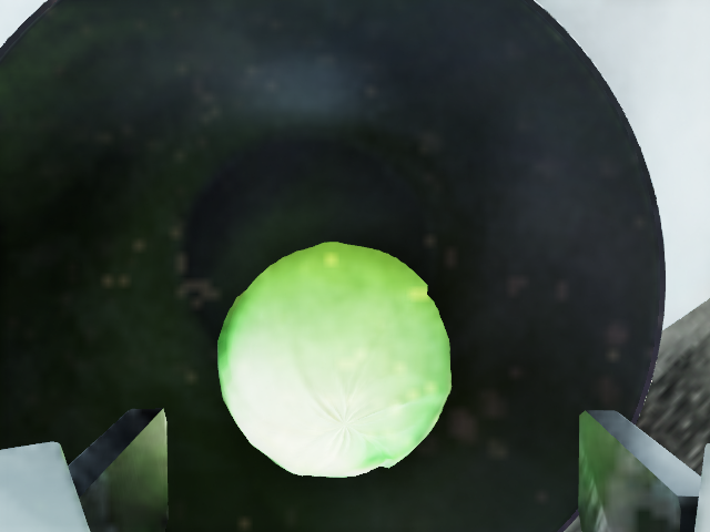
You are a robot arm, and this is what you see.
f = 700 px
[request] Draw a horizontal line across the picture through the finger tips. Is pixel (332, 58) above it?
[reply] Yes.
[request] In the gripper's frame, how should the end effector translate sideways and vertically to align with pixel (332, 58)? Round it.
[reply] Left by 1cm and up by 8cm.
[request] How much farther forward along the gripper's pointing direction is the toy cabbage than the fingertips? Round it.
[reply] 3cm.
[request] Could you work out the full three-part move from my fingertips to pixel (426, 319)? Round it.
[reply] Right by 1cm, up by 2cm and forward by 4cm.
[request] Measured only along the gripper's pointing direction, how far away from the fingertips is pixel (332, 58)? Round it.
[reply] 7cm.
